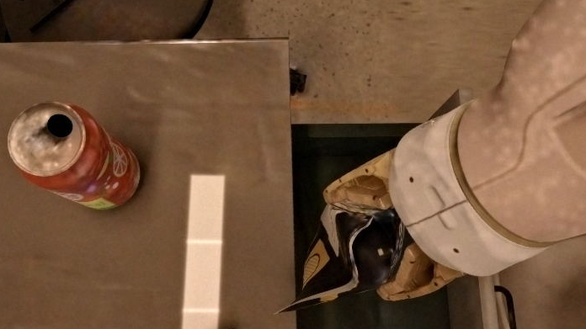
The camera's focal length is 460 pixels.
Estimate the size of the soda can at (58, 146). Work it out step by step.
True size ~ 11.7 cm
Endpoints: (11, 126), (139, 180)
Apparent size = sqrt((139 - 11)**2 + (180 - 126)**2) = 139 px
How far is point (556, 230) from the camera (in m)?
0.198
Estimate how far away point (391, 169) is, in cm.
26.6
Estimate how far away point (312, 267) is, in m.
0.403
